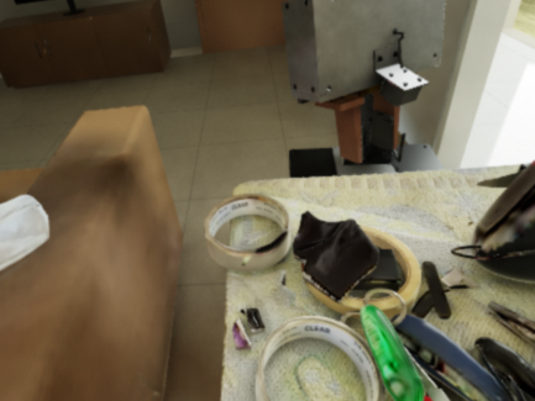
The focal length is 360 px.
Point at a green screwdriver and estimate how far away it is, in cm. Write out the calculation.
Pixel: (384, 334)
Edge pixels: (380, 373), (411, 357)
Apparent size = √((411 - 380)² + (373 - 357)²) = 35 px
Real size ≈ 2.5 cm
Depth = focal length · real size / apparent size = 360 · 2.5 / 35 = 25.7 cm
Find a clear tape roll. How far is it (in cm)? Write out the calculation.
Pixel: (253, 263)
Edge pixels: (205, 232), (290, 232)
Apparent size = 290 - 205 = 85 px
Real size ≈ 8.9 cm
Depth = focal length · real size / apparent size = 360 · 8.9 / 85 = 37.7 cm
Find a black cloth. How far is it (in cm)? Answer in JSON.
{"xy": [337, 259], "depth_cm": 33.7}
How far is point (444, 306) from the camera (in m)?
0.32
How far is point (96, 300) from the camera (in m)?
0.67
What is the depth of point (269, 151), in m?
2.03
